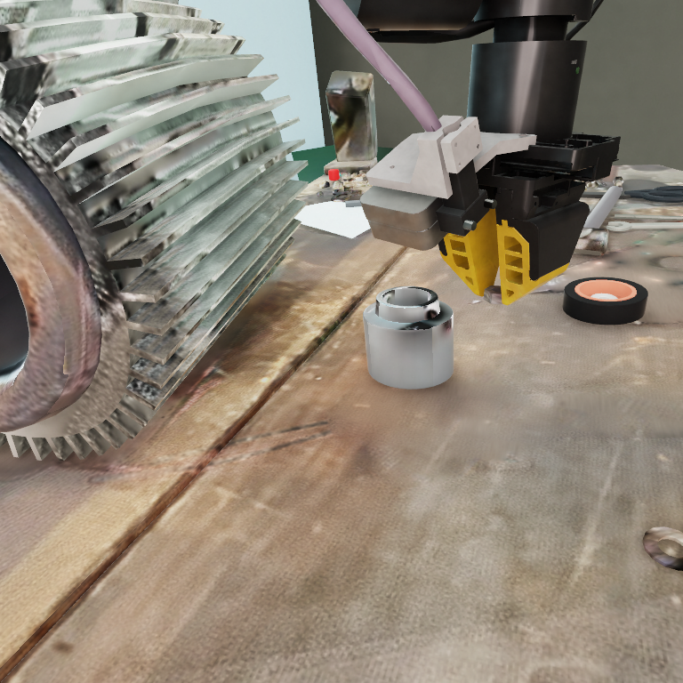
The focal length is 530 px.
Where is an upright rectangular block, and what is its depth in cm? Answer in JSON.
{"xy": [340, 92], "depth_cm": 106.6}
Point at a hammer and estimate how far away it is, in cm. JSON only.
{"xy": [591, 241], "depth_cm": 62.3}
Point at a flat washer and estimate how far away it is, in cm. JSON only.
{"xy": [660, 534], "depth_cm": 28.0}
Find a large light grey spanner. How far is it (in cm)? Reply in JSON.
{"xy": [669, 225], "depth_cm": 68.8}
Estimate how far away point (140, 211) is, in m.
0.279
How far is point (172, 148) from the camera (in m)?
0.307
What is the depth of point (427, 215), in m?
0.246
